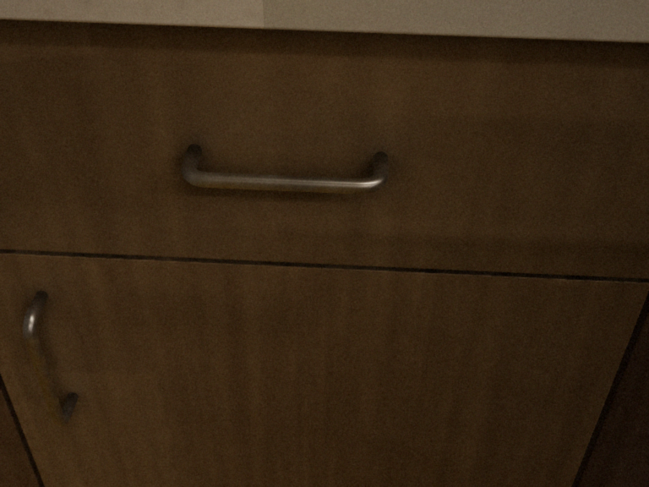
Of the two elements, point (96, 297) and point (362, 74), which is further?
point (96, 297)

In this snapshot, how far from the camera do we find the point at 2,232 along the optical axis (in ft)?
1.481

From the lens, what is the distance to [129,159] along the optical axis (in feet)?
1.354

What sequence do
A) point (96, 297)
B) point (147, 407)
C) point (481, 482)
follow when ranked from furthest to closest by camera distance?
1. point (481, 482)
2. point (147, 407)
3. point (96, 297)

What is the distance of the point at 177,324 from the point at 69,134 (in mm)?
148

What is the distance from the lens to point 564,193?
0.412 meters

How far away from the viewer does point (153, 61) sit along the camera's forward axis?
0.375 meters

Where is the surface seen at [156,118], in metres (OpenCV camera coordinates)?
(-0.088, -0.066, 0.396)

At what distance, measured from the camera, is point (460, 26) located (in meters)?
0.325

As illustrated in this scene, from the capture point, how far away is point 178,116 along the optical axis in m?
0.394

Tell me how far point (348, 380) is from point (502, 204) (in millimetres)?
176

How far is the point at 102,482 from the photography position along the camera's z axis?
61.7 centimetres

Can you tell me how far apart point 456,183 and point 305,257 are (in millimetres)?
102

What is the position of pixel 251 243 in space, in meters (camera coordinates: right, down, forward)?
(-0.044, 0.000, 0.447)

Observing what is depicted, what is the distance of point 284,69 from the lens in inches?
14.71

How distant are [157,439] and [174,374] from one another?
8.0 centimetres

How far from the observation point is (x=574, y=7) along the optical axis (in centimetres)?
31.7

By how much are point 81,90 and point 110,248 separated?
10.7 centimetres

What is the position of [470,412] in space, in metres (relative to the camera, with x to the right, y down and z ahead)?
(0.104, 0.120, 0.535)

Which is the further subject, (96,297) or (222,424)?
(222,424)

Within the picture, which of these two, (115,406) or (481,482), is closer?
(115,406)

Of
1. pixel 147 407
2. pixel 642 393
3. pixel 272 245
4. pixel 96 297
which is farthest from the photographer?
pixel 147 407

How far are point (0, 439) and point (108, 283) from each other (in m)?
0.207
